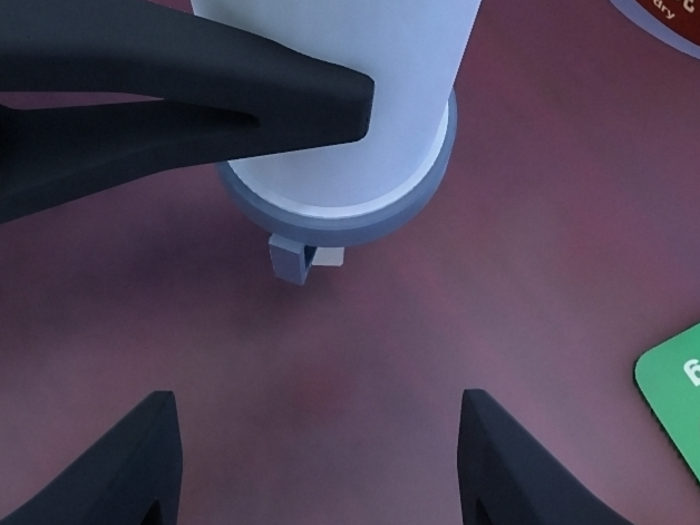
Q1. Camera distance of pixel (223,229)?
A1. 30.4 centimeters

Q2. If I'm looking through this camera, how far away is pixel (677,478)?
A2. 28.6 centimeters

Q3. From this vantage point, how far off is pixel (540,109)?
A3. 32.2 centimeters

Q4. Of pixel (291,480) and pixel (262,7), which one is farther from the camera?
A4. Pixel (291,480)

